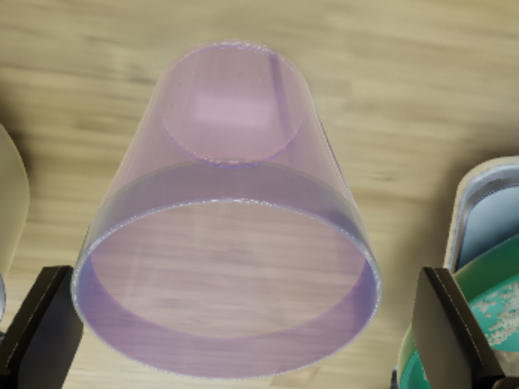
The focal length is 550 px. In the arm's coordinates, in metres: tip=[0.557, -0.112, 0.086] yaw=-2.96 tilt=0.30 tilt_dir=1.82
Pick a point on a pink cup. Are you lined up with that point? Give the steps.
Pink cup: at (224, 272)
Spot straight below the gripper: (246, 127)
Error right in the picture ~ -0.007 m
Error up in the picture ~ -0.024 m
Picture right, in the arm's axes = (cos(yaw), sin(yaw)) = (cos(-2.96), sin(-2.96)) = (-0.984, -0.181)
Picture up, in the arm's axes = (-sin(yaw), cos(yaw)) = (0.181, -0.984)
Move = error right * picture right + error up * picture up = -0.007 * (-0.984, -0.181) + (-0.024) * (0.181, -0.984) = (0.003, 0.025) m
New position = tip + move = (0.557, -0.112) + (0.003, 0.025) = (0.560, -0.087) m
Length of the move = sqrt(0.003**2 + 0.025**2) = 0.025 m
Lined up (within 0.02 m)? 0.025 >= 0.02, so no
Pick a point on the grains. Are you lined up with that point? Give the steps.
Grains: at (518, 289)
Spot straight below the gripper: (246, 127)
Error right in the picture ~ 0.110 m
Error up in the picture ~ -0.066 m
Picture right, in the arm's axes = (cos(yaw), sin(yaw)) = (cos(-2.96), sin(-2.96)) = (-0.984, -0.181)
Picture up, in the arm's axes = (-sin(yaw), cos(yaw)) = (0.181, -0.984)
Move = error right * picture right + error up * picture up = 0.110 * (-0.984, -0.181) + (-0.066) * (0.181, -0.984) = (-0.120, 0.045) m
New position = tip + move = (0.557, -0.112) + (-0.120, 0.045) = (0.437, -0.067) m
Length of the move = sqrt((-0.120)**2 + 0.045**2) = 0.128 m
Lined up (within 0.02 m)? 0.128 >= 0.02, so no
